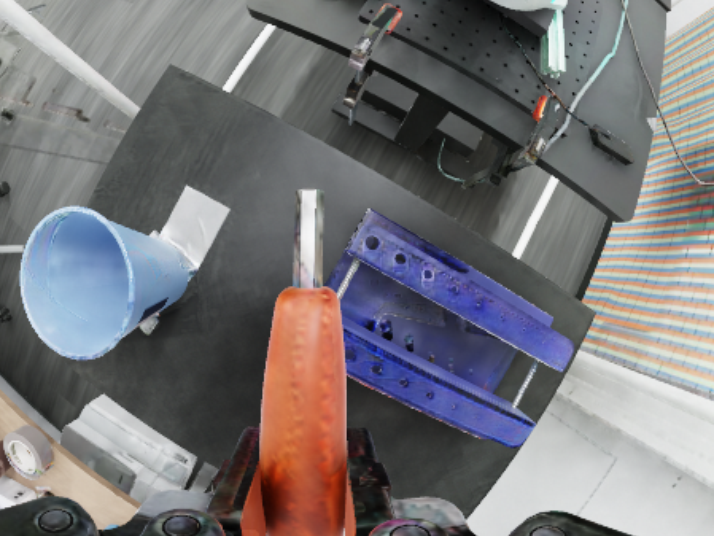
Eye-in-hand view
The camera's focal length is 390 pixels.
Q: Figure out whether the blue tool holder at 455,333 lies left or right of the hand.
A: right
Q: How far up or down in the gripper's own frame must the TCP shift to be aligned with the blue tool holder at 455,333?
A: down by 23 millimetres
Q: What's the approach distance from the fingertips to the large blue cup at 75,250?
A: 152 millimetres
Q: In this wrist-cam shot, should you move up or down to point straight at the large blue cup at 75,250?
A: up
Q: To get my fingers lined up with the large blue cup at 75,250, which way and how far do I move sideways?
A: left by 176 millimetres
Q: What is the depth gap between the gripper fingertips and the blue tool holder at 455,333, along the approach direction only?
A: 238 millimetres
